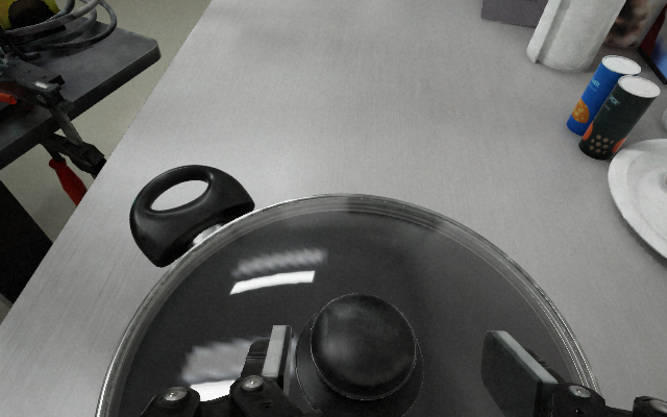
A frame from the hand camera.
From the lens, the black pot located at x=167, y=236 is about 26.5 centimeters away.
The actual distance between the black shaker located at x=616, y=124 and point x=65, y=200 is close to 177.8 centimeters.
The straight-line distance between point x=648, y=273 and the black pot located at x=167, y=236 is 42.4 centimeters.
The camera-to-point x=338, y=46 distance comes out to 64.6 centimeters.
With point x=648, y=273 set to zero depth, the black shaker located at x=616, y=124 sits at 6.7 centimeters.
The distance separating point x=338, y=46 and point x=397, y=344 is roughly 56.6 centimeters.
